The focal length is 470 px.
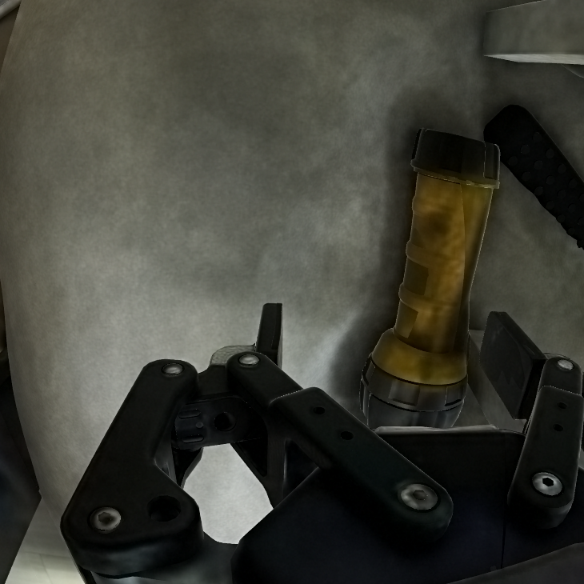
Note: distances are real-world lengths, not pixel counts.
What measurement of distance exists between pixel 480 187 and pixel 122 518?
25.3 centimetres

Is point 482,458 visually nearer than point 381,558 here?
No

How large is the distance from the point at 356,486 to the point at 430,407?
230 mm

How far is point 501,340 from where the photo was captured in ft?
0.481

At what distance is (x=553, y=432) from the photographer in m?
0.082

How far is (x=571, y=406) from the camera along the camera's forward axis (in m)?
0.090

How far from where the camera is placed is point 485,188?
25.7cm

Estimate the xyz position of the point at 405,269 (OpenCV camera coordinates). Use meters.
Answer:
(0.072, -0.015, 0.293)

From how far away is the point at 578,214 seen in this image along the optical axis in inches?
11.93

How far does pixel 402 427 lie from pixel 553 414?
0.111 feet

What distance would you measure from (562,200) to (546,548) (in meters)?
0.301

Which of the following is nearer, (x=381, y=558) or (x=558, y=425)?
(x=381, y=558)

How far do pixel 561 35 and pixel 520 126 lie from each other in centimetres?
9.7

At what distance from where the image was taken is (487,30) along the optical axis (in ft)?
0.821

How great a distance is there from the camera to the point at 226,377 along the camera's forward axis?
11.9 centimetres

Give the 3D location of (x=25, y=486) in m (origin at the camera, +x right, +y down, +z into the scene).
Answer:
(-0.243, 0.176, 0.353)

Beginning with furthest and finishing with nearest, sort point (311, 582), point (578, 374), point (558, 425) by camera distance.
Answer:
1. point (578, 374)
2. point (558, 425)
3. point (311, 582)

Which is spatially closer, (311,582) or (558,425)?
(311,582)

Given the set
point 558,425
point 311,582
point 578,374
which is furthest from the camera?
point 578,374

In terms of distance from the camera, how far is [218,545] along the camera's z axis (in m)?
0.074

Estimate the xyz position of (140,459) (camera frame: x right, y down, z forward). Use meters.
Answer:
(-0.028, 0.031, 0.081)

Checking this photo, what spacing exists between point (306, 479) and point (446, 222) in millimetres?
212

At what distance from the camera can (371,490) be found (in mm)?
71
